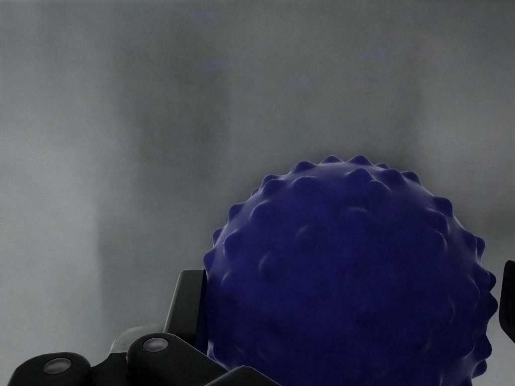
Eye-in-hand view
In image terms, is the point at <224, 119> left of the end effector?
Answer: Yes
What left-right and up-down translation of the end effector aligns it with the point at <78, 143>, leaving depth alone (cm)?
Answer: Slide 8.9 centimetres to the left and 3.5 centimetres up.
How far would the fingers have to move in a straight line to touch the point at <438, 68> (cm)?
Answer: About 8.0 centimetres.
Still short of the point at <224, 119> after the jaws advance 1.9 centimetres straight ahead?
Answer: Yes
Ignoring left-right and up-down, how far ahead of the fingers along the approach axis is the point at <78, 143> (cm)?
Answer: Looks like 3.4 centimetres.
